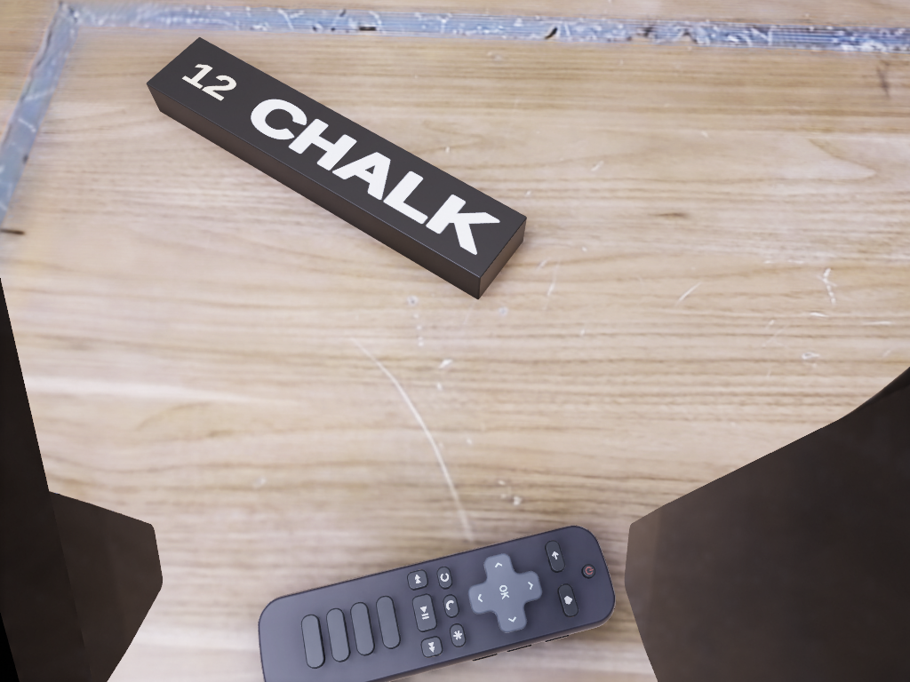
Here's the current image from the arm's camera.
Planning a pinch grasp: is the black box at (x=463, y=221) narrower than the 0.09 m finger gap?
yes
